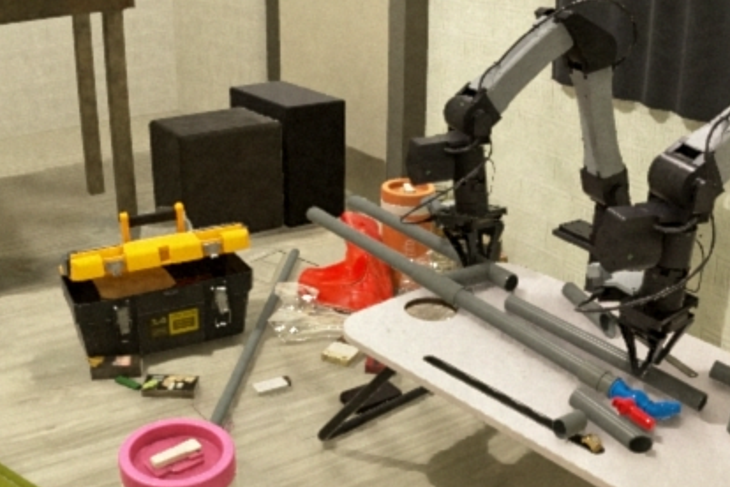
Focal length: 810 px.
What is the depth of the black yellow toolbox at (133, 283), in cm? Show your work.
Actual size ≈ 38.0 cm
Edges: (65, 296), (246, 264)
Size in pixels = √((246 − 65)² + (296 − 264)²) = 184 px
Depth = focal length × actual size ÷ size in pixels = 810 × 38.0 ÷ 184 = 167.3 cm
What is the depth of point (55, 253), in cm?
208.9
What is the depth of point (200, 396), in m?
1.452
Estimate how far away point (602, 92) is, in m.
1.254
